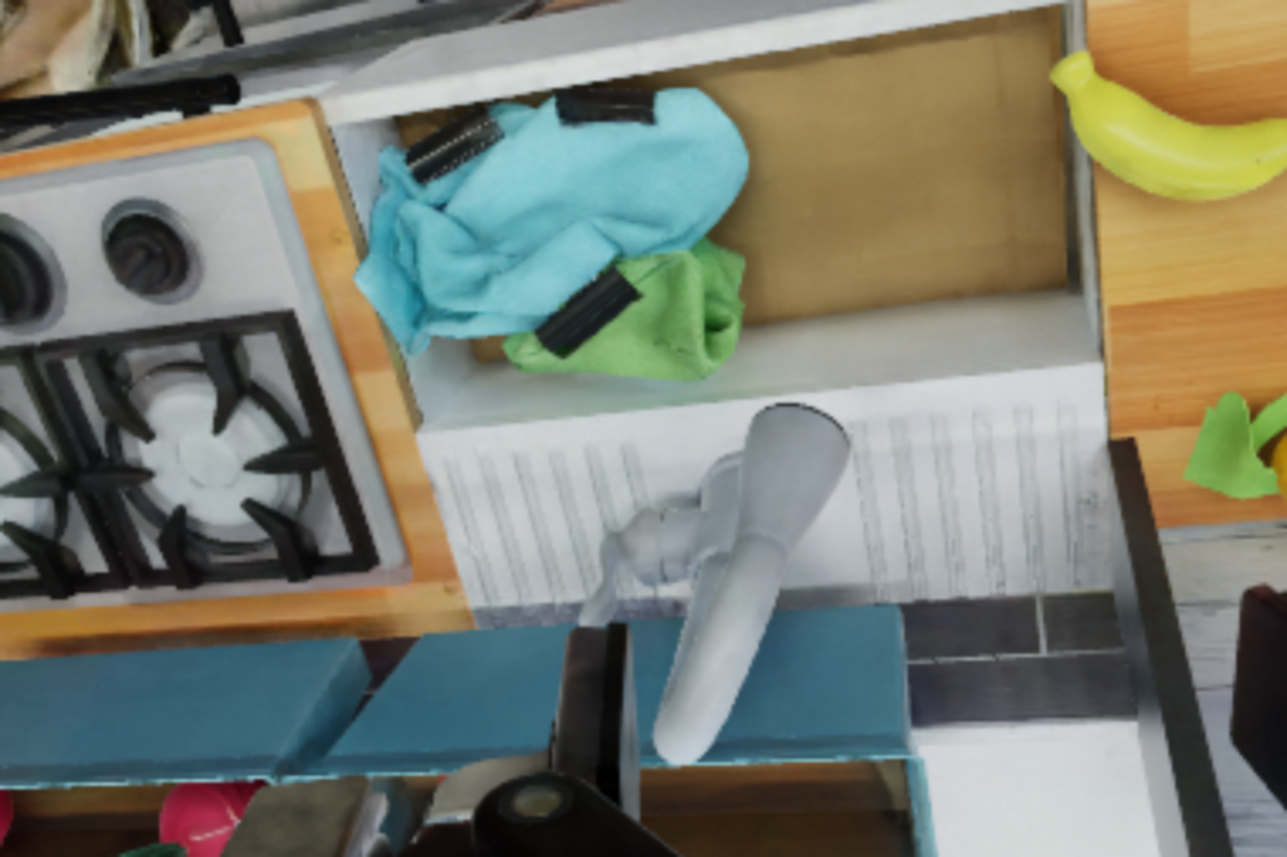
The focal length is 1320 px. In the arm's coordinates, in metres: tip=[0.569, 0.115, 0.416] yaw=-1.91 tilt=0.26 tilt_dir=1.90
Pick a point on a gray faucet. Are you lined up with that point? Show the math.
Gray faucet: pixel (699, 706)
Spot straight below the gripper: (945, 11)
Gap right in the picture ~ -0.067 m
Gap up in the picture ~ -0.162 m
Picture right, in the arm's axes = (cos(yaw), sin(yaw)) = (cos(-1.91), sin(-1.91)) = (-0.333, -0.943)
Picture up, in the arm's axes = (-sin(yaw), cos(yaw)) = (0.943, -0.333)
Move = gap right * picture right + gap up * picture up = -0.067 * (-0.333, -0.943) + (-0.162) * (0.943, -0.333) = (-0.130, 0.117) m
Target = tip + move = (0.569, 0.115) + (-0.130, 0.117) = (0.439, 0.232) m
Length of the move = sqrt((-0.130)**2 + 0.117**2) = 0.175 m
Lined up (within 0.02 m)? 0.175 >= 0.02, so no
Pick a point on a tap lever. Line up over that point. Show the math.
Tap lever: pixel (645, 557)
Spot straight below the gripper: (945, 11)
Gap right in the picture ~ -0.120 m
Gap up in the picture ~ -0.205 m
Picture right, in the arm's axes = (cos(yaw), sin(yaw)) = (cos(-1.91), sin(-1.91)) = (-0.333, -0.943)
Picture up, in the arm's axes = (-sin(yaw), cos(yaw)) = (0.943, -0.333)
Move = gap right * picture right + gap up * picture up = -0.120 * (-0.333, -0.943) + (-0.205) * (0.943, -0.333) = (-0.153, 0.181) m
Target = tip + move = (0.569, 0.115) + (-0.153, 0.181) = (0.416, 0.296) m
Length of the move = sqrt((-0.153)**2 + 0.181**2) = 0.237 m
Lined up before moving (within 0.02 m)? 0.237 >= 0.02, so no
